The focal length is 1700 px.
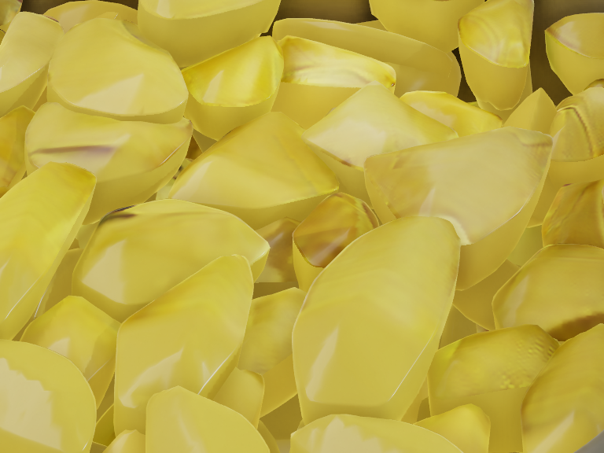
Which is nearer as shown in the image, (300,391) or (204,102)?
(300,391)

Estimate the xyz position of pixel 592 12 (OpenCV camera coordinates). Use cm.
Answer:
(8.9, -6.6, 52.2)

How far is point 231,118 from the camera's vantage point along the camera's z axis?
49.8 centimetres

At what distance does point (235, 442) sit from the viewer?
1.223 ft

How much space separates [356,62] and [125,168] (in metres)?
0.080

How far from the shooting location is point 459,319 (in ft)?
1.500

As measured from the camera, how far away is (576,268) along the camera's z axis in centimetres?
42.0

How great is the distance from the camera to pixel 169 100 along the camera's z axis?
49.3 centimetres

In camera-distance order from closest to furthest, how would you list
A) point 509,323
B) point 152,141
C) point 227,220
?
1. point 509,323
2. point 227,220
3. point 152,141

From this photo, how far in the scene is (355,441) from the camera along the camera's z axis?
36.5 centimetres

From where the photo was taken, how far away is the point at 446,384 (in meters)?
0.394

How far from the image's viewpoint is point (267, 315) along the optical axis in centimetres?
42.4

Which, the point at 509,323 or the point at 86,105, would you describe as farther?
the point at 86,105

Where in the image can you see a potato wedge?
(141,85)

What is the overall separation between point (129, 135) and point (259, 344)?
95mm

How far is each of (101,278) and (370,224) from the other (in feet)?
0.233

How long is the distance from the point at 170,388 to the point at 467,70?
0.532 ft

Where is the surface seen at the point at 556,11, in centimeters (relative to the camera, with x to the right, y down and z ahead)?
(8.0, -6.7, 53.1)
